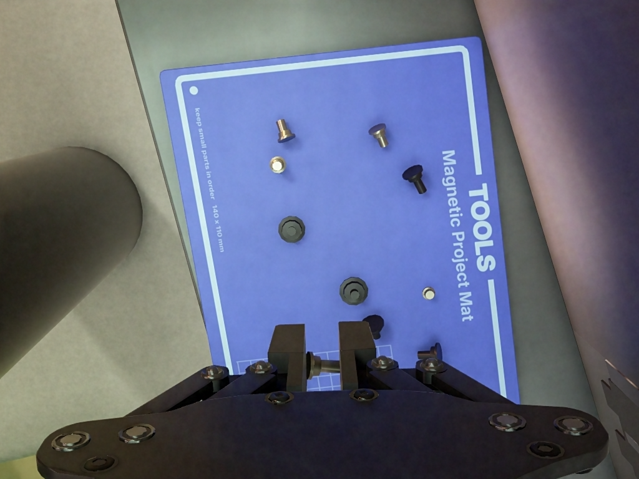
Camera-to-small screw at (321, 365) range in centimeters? 18.6
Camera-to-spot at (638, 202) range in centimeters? 18.2
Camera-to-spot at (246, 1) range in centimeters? 26.6
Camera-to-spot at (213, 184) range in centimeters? 27.6
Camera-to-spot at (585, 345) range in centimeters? 28.0
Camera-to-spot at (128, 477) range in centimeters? 11.2
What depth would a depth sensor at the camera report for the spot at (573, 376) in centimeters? 29.5
